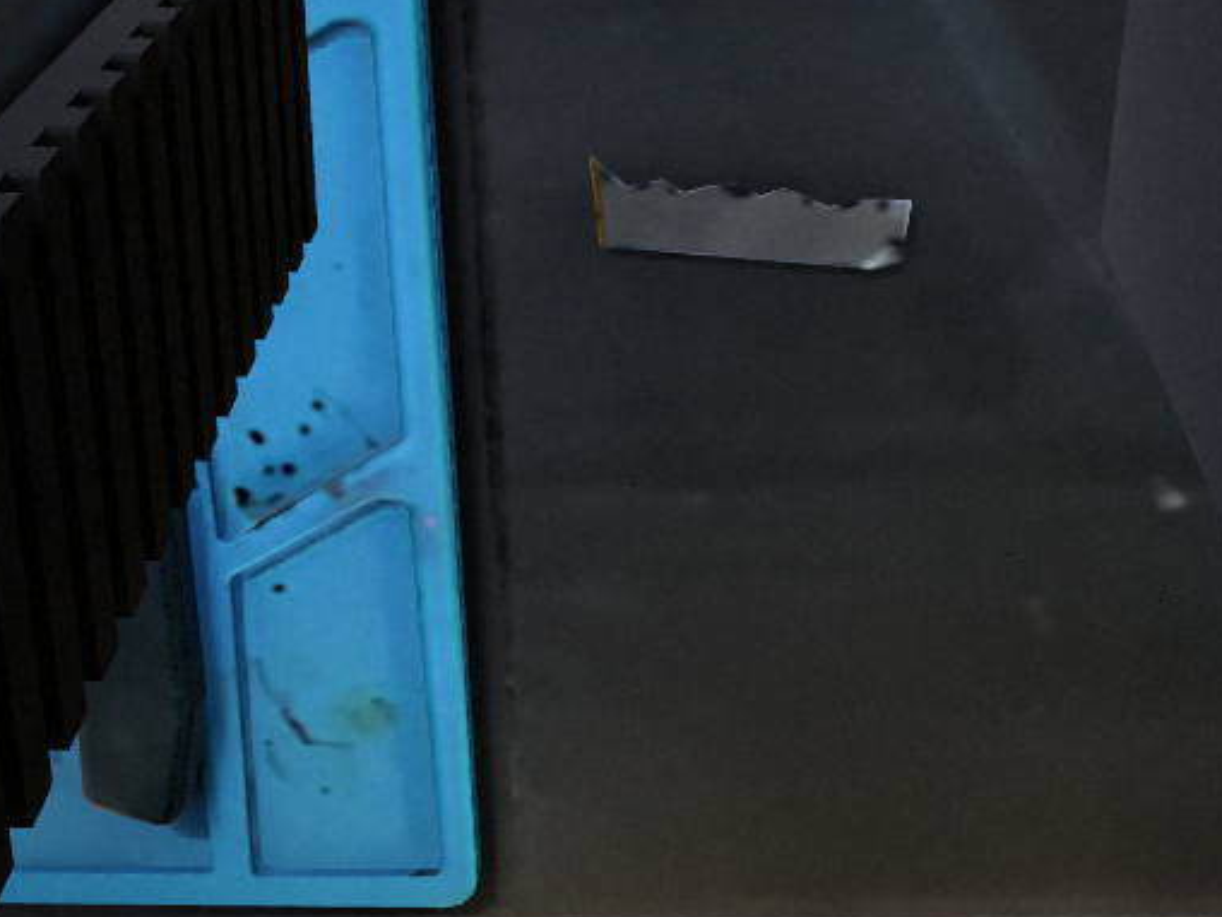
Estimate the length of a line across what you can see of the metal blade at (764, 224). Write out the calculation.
Physical size ≈ 4.0 cm
Endpoints: (594, 201), (904, 243)
Size in the image = √((904 - 594)² + (243 - 201)²) = 313 px
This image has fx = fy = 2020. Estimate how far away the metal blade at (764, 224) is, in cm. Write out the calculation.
Distance from the camera = focal length · physical size / size in the image = 2020 · 4.0 / 313 = 25.8 cm
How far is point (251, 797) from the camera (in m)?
0.291
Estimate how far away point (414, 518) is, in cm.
27.0
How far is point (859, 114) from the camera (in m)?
0.254
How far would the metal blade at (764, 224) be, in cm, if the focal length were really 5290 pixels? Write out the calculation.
Distance from the camera = focal length · physical size / size in the image = 5290 · 4.0 / 313 = 67.6 cm
